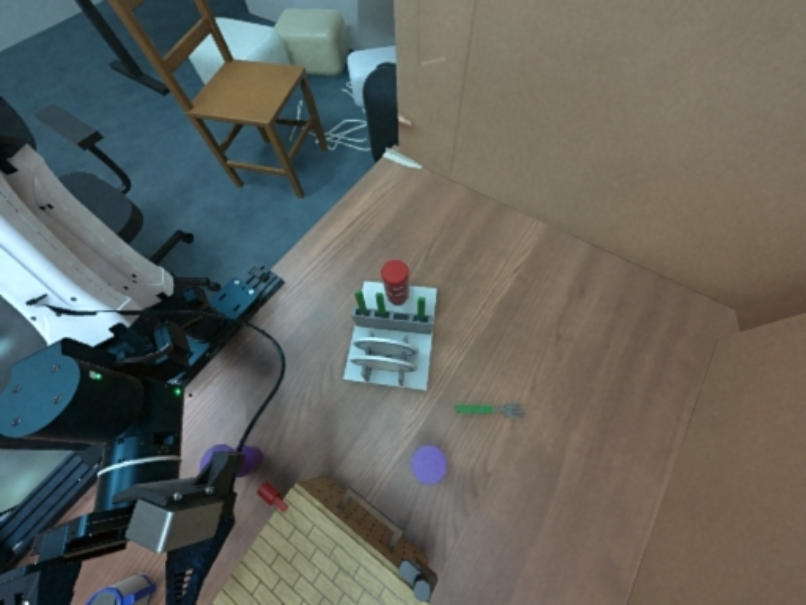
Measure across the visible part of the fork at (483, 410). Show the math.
Actual span ≈ 9.4 cm
Opposite edges: (455, 410), (511, 410)
Span in pixels = 511 - 455 = 56 px
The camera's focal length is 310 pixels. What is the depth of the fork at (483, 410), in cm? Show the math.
Distance from the camera = focal length · actual span / span in pixels = 310 · 9.4 / 56 = 52.0 cm
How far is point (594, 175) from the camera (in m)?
0.54
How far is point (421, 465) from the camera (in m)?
0.41
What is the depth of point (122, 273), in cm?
38.4
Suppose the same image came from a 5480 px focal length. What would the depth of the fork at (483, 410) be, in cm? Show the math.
Distance from the camera = focal length · actual span / span in pixels = 5480 · 9.4 / 56 = 919.9 cm
